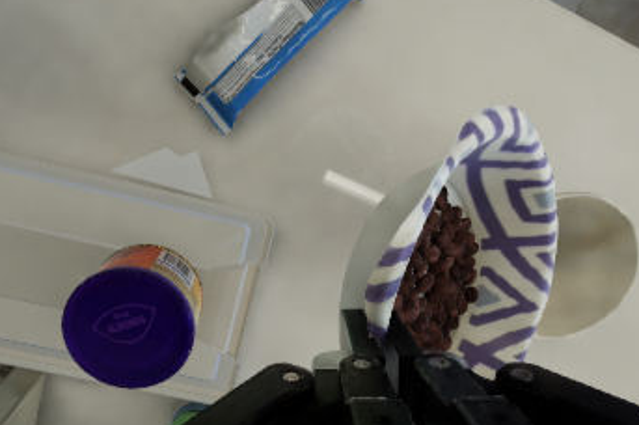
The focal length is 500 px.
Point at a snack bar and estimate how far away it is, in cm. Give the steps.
Location: (220, 79)
Edges: (249, 9), (295, 55)
Size in the image = sqrt((295 - 249)^2 + (55 - 9)^2) = 65 px
Real size ≈ 4.1 cm
Distance = focal length * real size / size in the image = 500 * 4.1 / 65 = 31.5 cm
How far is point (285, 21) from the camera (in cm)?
33.1
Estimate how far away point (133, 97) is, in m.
0.358
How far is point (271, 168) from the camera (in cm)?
37.6
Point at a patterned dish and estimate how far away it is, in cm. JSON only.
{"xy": [479, 181], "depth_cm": 22.2}
